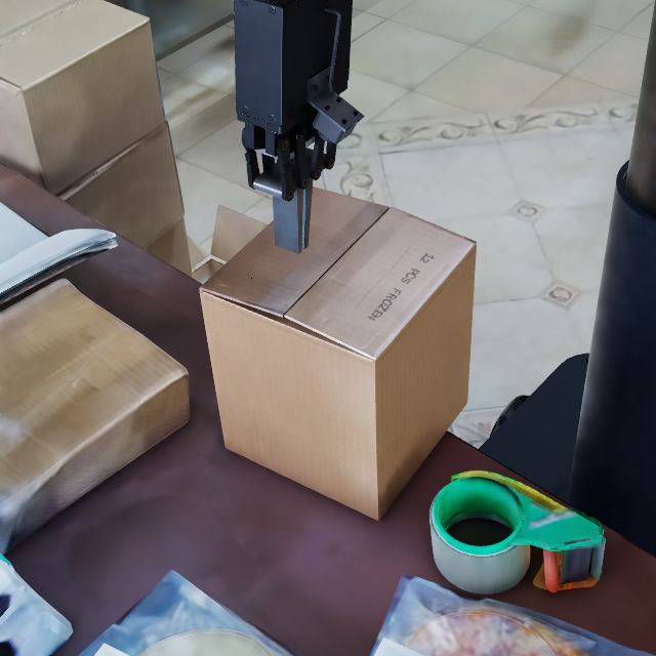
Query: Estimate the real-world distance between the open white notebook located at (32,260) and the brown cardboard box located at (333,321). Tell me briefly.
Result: About 41 cm.
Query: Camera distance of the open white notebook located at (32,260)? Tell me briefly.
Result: Close to 113 cm.
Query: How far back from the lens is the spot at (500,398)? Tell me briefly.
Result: Close to 210 cm.
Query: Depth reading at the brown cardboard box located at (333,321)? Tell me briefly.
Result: The brown cardboard box located at (333,321) sits about 87 cm away.
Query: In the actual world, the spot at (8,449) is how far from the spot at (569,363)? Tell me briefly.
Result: Roughly 104 cm.
